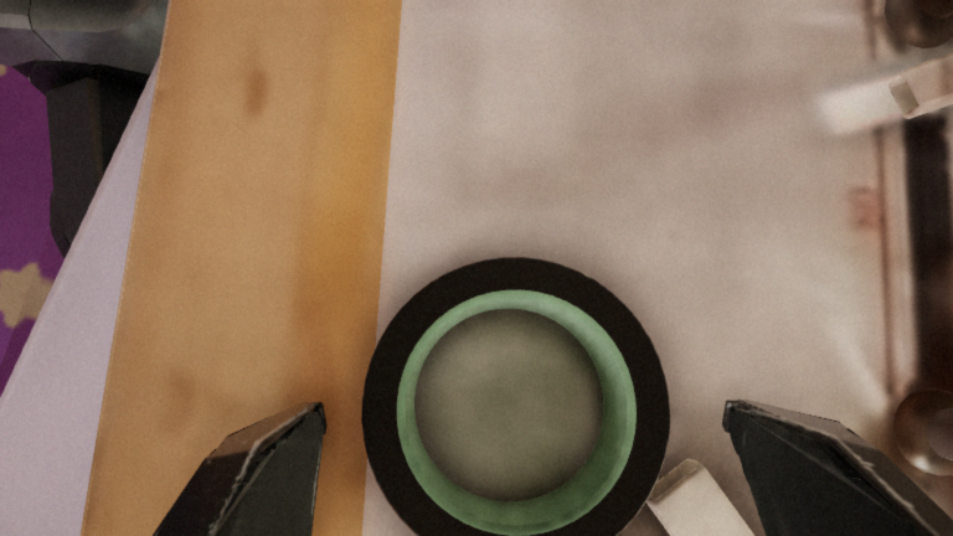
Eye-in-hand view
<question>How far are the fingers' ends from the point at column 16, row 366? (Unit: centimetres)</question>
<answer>approximately 12.1 cm</answer>
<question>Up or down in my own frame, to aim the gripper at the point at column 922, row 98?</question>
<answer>up</answer>
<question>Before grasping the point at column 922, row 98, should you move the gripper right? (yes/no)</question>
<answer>yes</answer>
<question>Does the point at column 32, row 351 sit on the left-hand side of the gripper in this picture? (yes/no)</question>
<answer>yes</answer>
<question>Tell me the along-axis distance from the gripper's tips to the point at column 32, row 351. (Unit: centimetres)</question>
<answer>approximately 3.6 cm</answer>
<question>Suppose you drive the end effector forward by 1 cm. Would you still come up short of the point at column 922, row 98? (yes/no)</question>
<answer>yes</answer>
